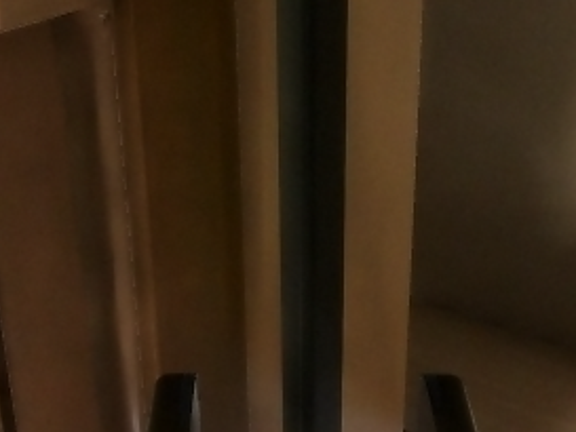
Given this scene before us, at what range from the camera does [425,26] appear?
1.268 ft

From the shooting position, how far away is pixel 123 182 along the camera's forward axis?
18.1 cm

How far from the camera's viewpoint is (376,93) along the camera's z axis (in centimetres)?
25.8

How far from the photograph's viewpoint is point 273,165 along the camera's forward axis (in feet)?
0.732

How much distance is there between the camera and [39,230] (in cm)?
18.1

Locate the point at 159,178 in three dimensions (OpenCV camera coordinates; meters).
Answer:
(-0.024, -0.007, 0.183)

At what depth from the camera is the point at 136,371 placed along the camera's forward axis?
0.200 m

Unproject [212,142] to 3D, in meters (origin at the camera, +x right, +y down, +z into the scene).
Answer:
(-0.015, -0.015, 0.194)

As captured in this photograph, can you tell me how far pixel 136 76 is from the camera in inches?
6.74

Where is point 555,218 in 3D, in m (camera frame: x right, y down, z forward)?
(0.106, 0.001, 0.387)

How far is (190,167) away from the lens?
0.625ft

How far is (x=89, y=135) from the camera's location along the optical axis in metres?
0.179
